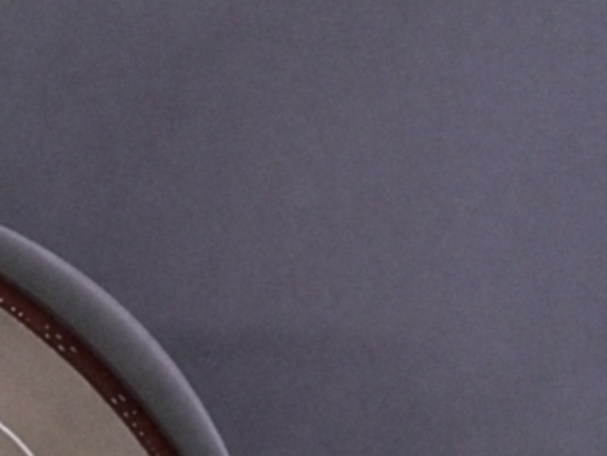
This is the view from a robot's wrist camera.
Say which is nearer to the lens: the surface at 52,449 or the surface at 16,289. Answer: the surface at 16,289
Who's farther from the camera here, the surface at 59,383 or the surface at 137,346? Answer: the surface at 59,383
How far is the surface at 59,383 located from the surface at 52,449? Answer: approximately 1.2cm
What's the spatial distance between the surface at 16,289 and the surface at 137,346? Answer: approximately 1.6cm
